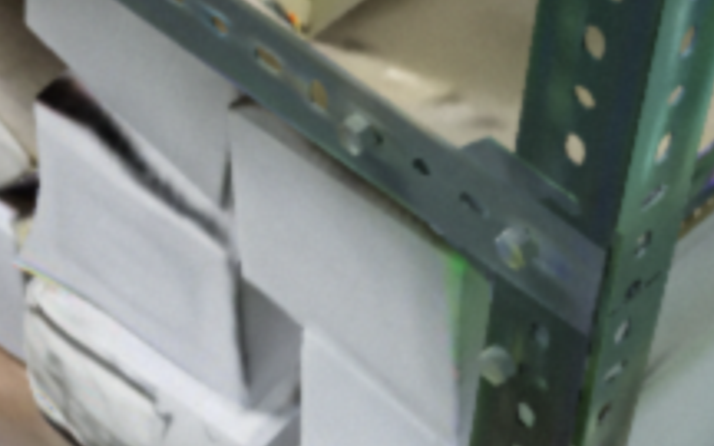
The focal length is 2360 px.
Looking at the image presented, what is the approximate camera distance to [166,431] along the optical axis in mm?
1100

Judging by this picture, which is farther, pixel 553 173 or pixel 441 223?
pixel 441 223

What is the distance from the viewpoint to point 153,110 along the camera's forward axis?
3.300 ft

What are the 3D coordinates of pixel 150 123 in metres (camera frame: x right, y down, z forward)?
(-0.088, -0.042, 1.016)

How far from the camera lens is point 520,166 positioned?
724 mm

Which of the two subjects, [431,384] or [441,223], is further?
[431,384]

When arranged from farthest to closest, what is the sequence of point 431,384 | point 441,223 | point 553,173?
point 431,384, point 441,223, point 553,173

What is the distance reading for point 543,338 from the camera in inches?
30.50

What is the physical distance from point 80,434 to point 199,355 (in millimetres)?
127

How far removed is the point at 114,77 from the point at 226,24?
8.95 inches

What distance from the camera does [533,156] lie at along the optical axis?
0.72 metres

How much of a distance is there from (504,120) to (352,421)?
0.821ft

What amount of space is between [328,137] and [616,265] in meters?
0.12

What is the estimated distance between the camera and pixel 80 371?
113.4 centimetres

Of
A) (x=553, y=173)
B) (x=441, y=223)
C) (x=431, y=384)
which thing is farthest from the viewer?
(x=431, y=384)

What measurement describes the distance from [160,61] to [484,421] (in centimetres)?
23.5

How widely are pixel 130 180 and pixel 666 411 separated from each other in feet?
0.82

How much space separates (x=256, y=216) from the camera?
0.96 m

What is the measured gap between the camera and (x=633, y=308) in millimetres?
768

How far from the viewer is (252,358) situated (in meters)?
1.05

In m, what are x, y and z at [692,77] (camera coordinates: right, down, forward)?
(0.098, -0.043, 0.689)

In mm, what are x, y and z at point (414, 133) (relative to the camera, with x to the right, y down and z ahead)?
(18, -28, 754)
